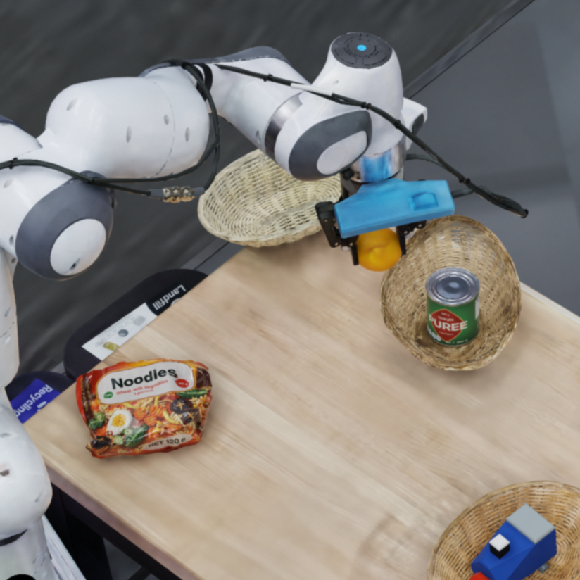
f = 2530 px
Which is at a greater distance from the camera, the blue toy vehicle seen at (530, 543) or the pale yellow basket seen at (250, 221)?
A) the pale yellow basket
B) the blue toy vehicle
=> A
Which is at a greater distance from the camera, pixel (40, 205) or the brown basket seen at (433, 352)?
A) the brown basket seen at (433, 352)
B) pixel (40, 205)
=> A
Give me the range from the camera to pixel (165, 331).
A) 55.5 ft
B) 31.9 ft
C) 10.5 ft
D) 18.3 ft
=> C
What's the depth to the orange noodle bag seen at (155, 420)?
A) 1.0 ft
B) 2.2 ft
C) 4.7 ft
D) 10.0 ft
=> D
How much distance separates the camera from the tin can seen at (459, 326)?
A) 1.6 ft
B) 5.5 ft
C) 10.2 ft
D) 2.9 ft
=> C
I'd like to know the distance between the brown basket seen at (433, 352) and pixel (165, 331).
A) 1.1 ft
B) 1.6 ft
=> A
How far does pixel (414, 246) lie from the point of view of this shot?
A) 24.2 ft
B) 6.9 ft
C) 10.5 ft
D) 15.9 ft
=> C
